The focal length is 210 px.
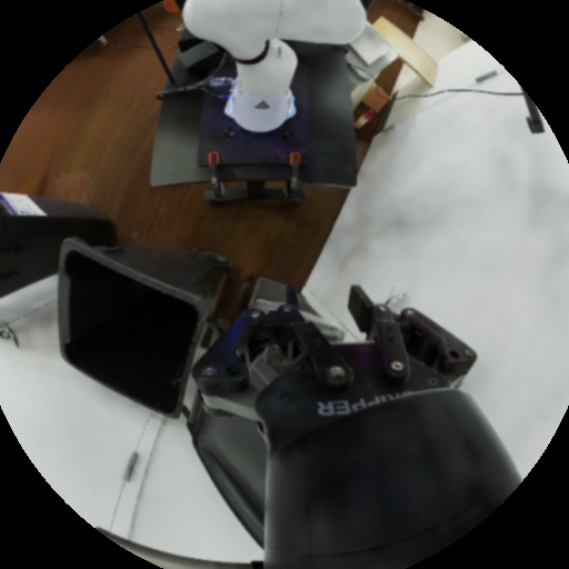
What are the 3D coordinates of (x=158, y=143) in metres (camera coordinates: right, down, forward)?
(-0.360, -0.401, 0.440)

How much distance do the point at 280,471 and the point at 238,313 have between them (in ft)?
4.652

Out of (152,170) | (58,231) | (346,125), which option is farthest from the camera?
(58,231)

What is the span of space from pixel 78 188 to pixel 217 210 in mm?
1247

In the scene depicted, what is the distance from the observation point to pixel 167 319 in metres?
1.106

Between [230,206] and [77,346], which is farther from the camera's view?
[230,206]

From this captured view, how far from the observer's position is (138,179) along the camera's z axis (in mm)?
1082

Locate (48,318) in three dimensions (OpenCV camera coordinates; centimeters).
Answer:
(-128.1, 18.4, 62.6)

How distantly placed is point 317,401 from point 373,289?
72.6 centimetres

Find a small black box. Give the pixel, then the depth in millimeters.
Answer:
(196, 61), 332 millimeters

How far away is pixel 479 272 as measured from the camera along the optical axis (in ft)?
1.114

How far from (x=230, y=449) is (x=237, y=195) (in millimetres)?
1226

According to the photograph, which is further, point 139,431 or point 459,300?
point 139,431

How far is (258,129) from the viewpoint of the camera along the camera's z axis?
1.420 ft

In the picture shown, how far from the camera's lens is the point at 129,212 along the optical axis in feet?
3.695

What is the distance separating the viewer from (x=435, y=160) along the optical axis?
572mm

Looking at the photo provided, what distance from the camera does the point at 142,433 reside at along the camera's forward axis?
1.747 feet

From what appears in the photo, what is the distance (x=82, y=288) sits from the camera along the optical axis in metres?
0.476
